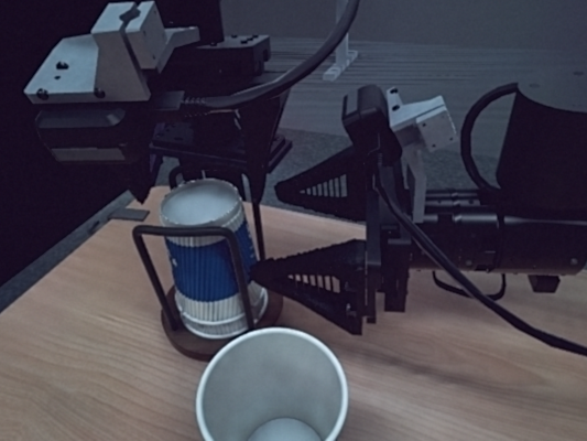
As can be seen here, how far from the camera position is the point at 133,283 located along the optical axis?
0.391m

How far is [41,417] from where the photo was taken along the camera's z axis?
0.290 m

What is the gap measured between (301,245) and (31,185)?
120.2 cm

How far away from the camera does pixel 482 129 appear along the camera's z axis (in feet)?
6.343

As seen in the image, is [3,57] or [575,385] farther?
[3,57]

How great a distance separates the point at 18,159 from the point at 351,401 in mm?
1318

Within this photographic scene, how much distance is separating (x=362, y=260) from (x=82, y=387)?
0.800ft

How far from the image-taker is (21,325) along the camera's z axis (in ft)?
1.172

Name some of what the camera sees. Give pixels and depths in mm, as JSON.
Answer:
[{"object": "brown round cup holder", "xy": [186, 347], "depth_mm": 314}]

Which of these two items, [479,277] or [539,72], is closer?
[539,72]

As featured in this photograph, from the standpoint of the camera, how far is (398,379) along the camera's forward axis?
0.982 ft

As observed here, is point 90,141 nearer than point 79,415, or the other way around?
point 90,141

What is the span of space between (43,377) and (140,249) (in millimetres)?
150

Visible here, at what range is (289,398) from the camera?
0.262m

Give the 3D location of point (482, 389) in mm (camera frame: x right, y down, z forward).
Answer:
(135, 121, 290)

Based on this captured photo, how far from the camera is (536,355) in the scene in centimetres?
30.9

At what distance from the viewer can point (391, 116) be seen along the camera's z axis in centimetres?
22.6

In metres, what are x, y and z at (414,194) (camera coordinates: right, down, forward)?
(0.072, -0.015, 0.241)
